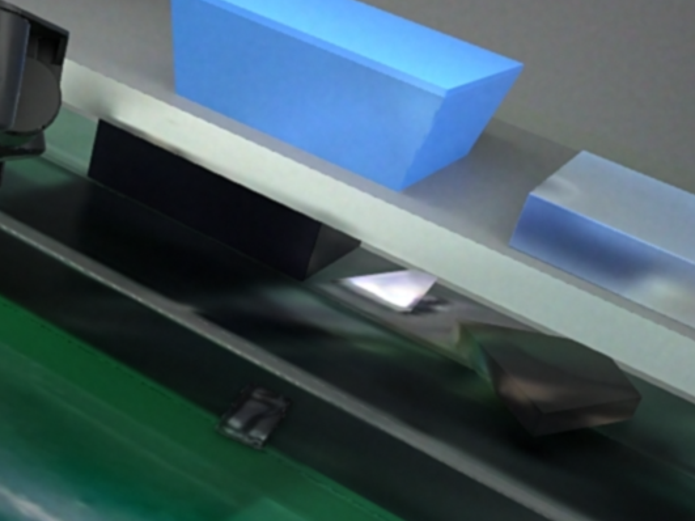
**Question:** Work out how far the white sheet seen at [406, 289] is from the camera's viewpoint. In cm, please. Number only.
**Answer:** 208

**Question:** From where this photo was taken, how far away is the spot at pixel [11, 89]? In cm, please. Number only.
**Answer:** 92

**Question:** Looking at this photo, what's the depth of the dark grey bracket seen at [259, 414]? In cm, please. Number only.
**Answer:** 150

